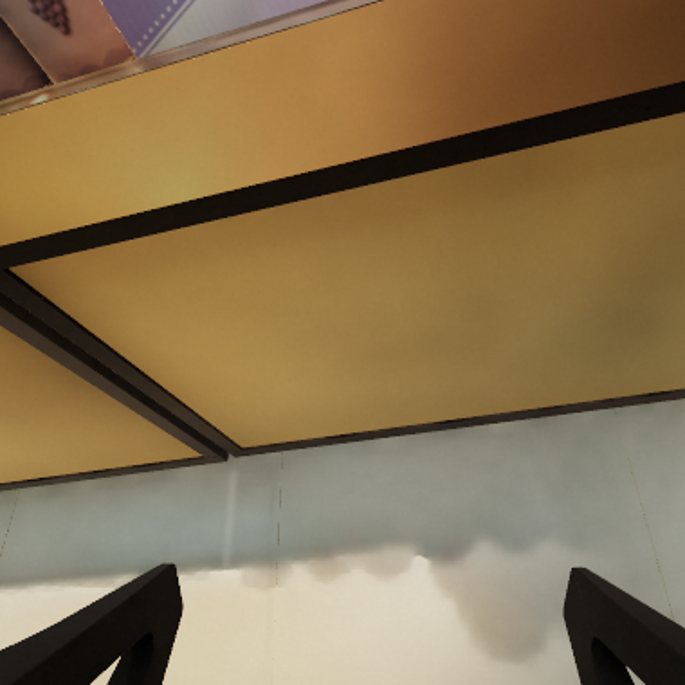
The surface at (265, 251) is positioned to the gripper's left.
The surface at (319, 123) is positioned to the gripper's left.
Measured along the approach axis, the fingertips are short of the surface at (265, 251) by 42 centimetres.
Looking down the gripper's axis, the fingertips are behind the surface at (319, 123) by 33 centimetres.
